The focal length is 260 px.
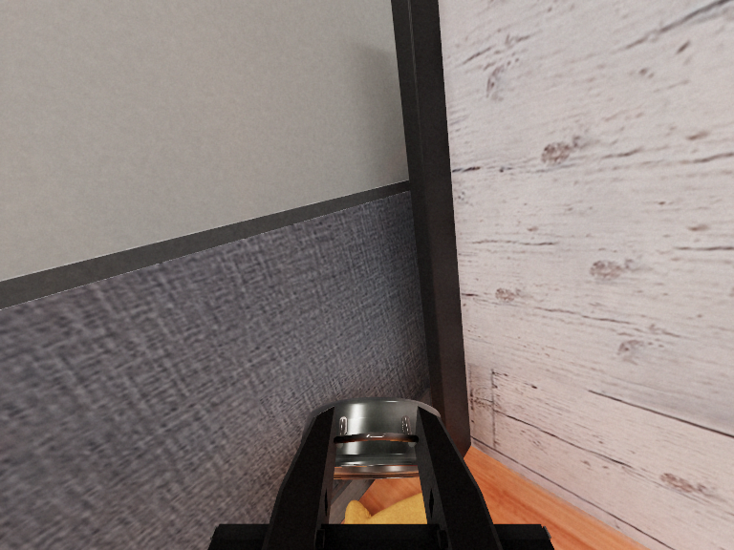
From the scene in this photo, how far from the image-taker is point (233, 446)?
16.9cm

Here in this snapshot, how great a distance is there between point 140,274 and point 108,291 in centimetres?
1.4

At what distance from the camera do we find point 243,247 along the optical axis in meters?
0.158

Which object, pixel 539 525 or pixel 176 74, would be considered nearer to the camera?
pixel 539 525

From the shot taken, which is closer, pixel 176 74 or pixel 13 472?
pixel 13 472

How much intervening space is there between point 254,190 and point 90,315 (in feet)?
0.340

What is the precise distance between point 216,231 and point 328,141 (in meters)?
0.111

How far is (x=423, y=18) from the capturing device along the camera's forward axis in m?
0.143

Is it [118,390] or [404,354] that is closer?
[118,390]

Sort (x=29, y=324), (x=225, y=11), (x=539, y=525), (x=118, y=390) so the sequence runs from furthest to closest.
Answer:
(x=225, y=11) > (x=118, y=390) > (x=29, y=324) > (x=539, y=525)

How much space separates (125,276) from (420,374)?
291 mm

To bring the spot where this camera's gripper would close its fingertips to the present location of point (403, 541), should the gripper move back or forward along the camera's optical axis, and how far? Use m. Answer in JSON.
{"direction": "back", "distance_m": 0.044}

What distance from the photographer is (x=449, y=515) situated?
0.076 m

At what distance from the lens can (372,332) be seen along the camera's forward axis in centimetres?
24.9

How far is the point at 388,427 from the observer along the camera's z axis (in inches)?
5.21

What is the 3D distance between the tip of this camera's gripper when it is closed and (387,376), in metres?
0.159

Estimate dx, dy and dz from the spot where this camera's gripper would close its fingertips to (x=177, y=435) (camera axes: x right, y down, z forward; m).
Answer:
(-0.110, 0.020, 0.026)

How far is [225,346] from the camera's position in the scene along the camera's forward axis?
0.157 meters

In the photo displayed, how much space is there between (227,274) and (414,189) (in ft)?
0.413

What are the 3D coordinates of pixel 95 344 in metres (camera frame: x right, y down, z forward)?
(-0.123, 0.031, 0.118)

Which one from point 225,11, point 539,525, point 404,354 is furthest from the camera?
point 404,354

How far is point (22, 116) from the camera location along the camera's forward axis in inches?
4.12

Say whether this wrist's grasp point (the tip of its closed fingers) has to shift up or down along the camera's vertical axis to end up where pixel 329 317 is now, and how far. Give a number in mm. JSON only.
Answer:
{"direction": "up", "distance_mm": 35}

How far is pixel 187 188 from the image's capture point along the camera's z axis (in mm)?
145

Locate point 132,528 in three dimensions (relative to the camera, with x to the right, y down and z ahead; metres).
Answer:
(-0.122, 0.132, 0.136)

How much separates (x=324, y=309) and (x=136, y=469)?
5.23 inches

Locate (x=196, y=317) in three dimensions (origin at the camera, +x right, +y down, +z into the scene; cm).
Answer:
(-9.5, 2.4, 14.5)
